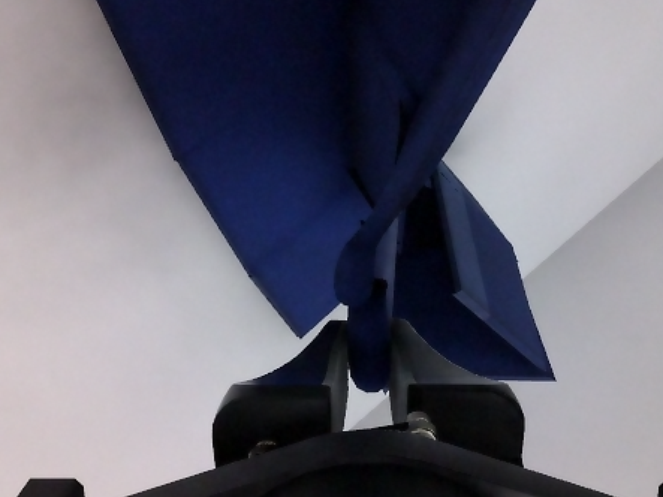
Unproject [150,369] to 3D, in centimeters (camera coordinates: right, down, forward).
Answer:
(-8.5, 5.7, 30.1)

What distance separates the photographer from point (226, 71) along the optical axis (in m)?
0.215

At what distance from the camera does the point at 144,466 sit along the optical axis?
0.354m

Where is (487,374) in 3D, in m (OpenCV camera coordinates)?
(0.065, 0.053, 0.260)

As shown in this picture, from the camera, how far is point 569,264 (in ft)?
2.086

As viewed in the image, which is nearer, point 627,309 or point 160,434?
point 160,434

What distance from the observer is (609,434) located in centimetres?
53.4

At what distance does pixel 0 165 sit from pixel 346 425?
408 mm

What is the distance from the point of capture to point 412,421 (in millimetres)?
122

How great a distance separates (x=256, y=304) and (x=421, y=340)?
16.8 cm

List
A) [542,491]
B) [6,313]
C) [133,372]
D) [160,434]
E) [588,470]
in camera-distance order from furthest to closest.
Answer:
[588,470]
[160,434]
[133,372]
[6,313]
[542,491]

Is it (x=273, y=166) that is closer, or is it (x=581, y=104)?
(x=273, y=166)

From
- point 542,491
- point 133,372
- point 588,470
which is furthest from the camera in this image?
point 588,470

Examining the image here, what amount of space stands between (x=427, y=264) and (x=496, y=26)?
0.166 m

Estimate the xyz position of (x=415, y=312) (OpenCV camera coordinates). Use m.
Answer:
(0.035, 0.026, 0.260)

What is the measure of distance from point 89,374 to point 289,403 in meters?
0.178

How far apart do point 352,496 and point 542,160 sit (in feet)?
1.344

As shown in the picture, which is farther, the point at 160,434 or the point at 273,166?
the point at 160,434

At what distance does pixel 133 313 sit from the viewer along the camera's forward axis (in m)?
0.269

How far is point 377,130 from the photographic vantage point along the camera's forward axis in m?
0.241

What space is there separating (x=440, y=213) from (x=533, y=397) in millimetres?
370

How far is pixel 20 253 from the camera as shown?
0.213m

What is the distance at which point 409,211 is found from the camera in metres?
0.290
